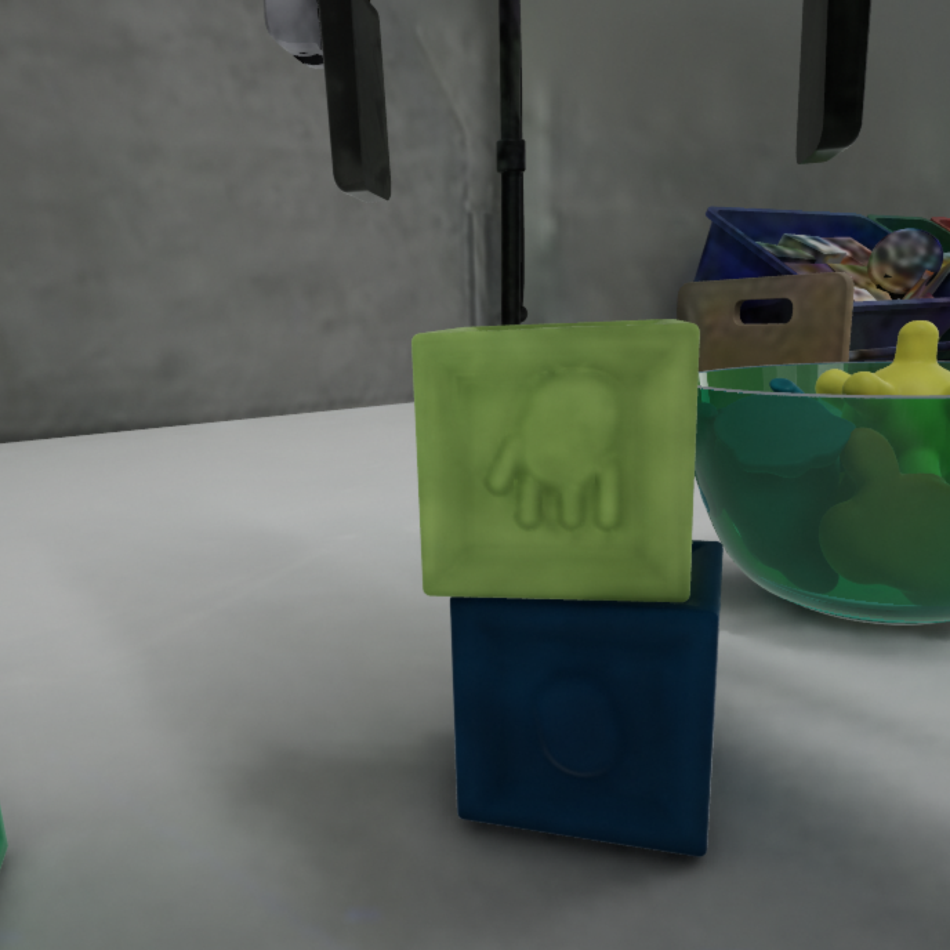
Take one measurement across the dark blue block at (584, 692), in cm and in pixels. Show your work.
True span ≈ 5.3 cm
Opposite edges: (452, 686), (714, 699)
Span in pixels = √((714 - 452)² + (699 - 686)²) = 262 px
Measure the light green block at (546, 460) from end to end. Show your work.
True span ≈ 5.3 cm
Opposite edges: (417, 460), (694, 460)
Span in pixels = 694 - 417 = 277 px
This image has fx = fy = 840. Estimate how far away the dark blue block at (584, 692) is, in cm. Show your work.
Depth = focal length × true span / span in pixels = 840 × 5.3 / 262 = 17.0 cm
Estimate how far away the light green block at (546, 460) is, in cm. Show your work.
Depth = focal length × true span / span in pixels = 840 × 5.3 / 277 = 16.1 cm
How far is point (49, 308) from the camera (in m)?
0.871
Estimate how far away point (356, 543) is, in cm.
42.7
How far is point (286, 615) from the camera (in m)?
0.326
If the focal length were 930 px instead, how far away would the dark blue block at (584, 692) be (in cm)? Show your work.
Depth = focal length × true span / span in pixels = 930 × 5.3 / 262 = 18.8 cm
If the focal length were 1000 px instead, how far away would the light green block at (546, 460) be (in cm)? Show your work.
Depth = focal length × true span / span in pixels = 1000 × 5.3 / 277 = 19.1 cm
